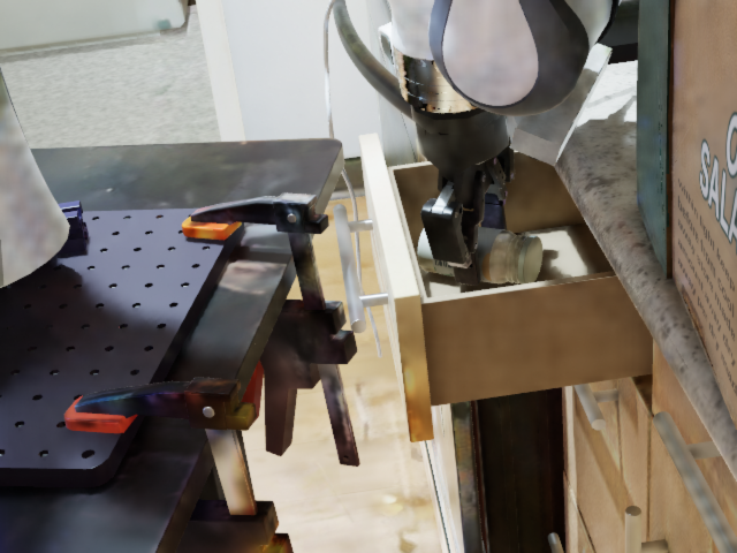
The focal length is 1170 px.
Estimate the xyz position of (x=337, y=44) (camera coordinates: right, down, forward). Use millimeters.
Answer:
(-71, -541, 2718)

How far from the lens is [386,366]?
2.235m

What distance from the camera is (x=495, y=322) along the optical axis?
0.842m

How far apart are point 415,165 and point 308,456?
3.522 feet

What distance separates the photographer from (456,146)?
895mm

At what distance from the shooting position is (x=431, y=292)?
1.002m

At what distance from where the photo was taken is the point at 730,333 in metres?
0.573

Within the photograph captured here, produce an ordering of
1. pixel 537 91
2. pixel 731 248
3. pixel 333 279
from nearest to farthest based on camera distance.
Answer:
pixel 731 248
pixel 537 91
pixel 333 279

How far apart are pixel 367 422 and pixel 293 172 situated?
1.196 m

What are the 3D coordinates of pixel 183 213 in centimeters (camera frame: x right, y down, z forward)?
(-13.8, -4.7, 86.8)

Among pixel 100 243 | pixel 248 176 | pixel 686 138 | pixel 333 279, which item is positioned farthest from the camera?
pixel 333 279

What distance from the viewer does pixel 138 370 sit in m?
0.687

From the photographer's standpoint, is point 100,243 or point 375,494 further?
point 375,494

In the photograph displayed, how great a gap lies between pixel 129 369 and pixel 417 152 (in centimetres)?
57.1

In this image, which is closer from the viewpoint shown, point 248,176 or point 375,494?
point 248,176

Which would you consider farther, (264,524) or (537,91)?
(537,91)

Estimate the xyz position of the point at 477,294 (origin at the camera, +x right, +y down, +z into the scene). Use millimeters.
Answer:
(78, 13, 831)

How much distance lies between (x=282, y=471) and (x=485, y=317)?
1.213 meters

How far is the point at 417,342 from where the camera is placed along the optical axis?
81.3 cm

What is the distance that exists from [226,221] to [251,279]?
0.164 feet

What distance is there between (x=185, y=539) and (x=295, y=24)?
2.147 m

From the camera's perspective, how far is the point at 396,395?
2149 mm

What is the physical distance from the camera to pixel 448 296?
2.733 ft
